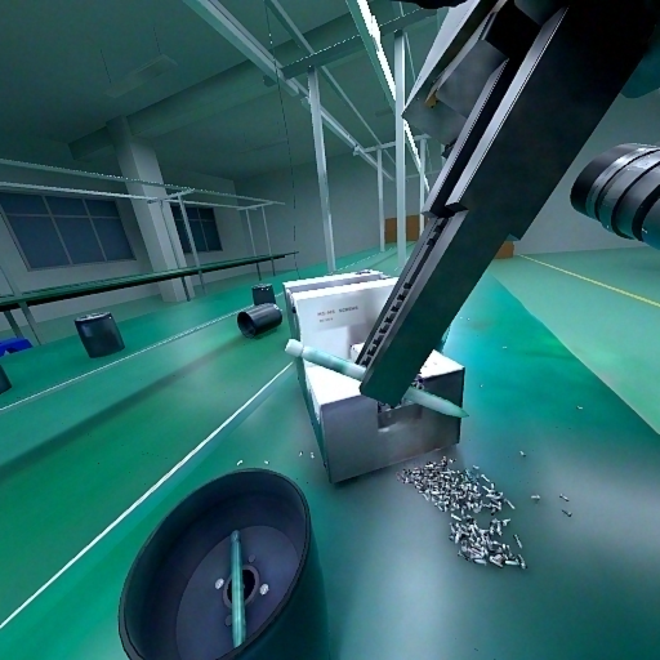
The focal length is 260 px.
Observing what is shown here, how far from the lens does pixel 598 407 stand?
0.276m

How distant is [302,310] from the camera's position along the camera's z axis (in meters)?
0.227

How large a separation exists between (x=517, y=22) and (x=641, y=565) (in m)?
0.272

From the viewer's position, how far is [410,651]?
5.12 inches

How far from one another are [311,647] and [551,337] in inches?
21.18

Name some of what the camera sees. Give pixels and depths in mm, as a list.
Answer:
- black cylinder [186, 623]: 103 mm

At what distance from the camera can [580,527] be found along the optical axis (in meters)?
0.173

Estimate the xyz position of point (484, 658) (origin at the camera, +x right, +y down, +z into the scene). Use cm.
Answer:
(7.5, 16.0, 12.6)

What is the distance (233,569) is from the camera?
116 millimetres

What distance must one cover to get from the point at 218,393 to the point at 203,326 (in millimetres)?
422

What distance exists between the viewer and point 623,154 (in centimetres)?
22.9

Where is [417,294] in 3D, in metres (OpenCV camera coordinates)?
(0.023, -0.009, 0.068)

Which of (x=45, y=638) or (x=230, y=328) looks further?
(x=230, y=328)

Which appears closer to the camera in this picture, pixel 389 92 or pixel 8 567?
pixel 8 567

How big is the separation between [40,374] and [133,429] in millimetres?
394

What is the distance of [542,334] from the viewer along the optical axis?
1.518 ft

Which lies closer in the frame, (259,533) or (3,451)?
(259,533)

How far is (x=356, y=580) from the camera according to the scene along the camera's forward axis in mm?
159
